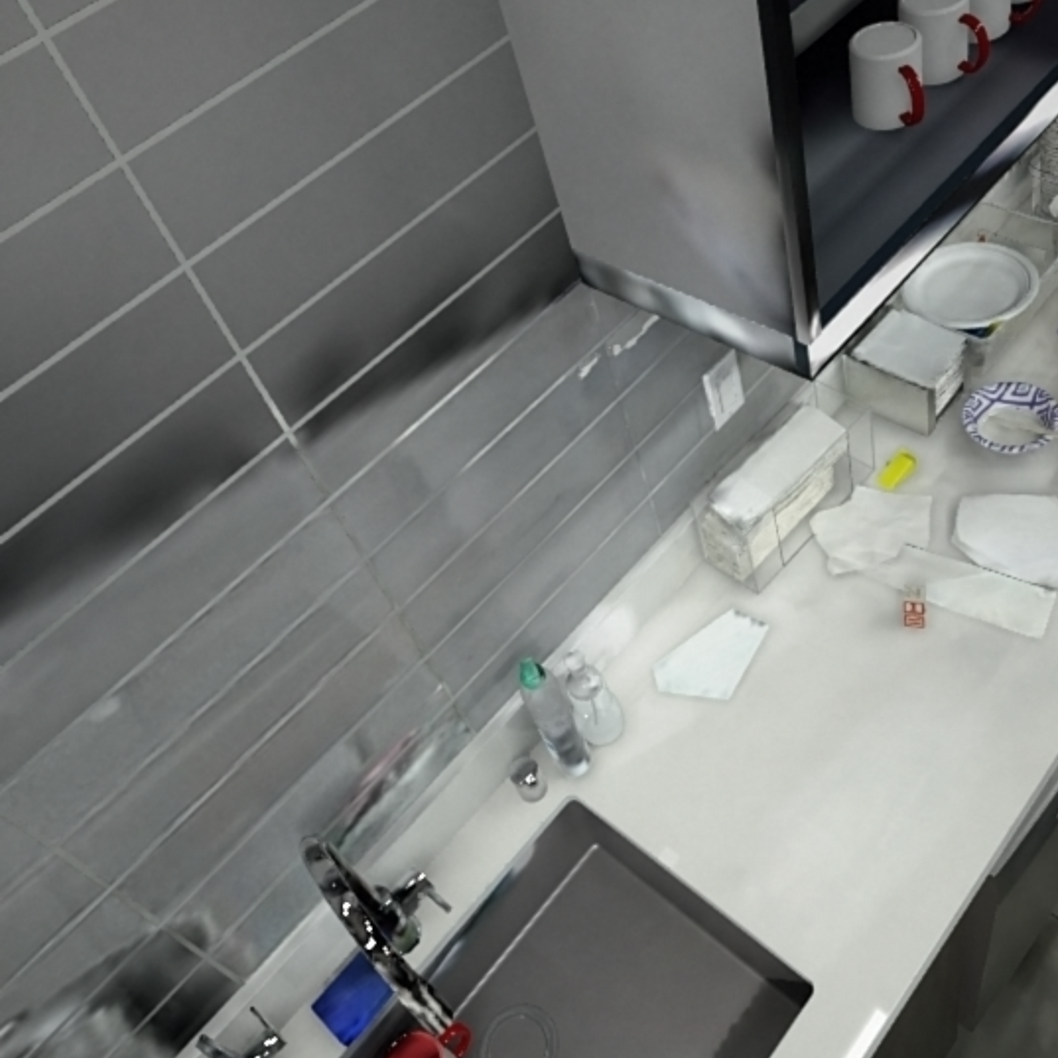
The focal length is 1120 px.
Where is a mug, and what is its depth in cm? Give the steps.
Location: (885, 101)
Edge pixels: (884, 22), (888, 129)
Apparent size = √((888 − 884)² + (129 − 22)²) = 107 px
Actual size ≈ 12.3 cm
Depth = focal length × actual size ÷ apparent size = 1120 × 12.3 ÷ 107 = 128.7 cm
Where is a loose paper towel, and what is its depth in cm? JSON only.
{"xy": [1023, 519], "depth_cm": 170.3}
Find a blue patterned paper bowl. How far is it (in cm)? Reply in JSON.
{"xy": [997, 402], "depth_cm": 186.9}
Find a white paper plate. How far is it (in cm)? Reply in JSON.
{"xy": [980, 284], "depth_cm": 194.5}
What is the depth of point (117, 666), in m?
1.046
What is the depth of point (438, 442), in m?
1.255
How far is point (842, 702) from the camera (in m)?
1.578
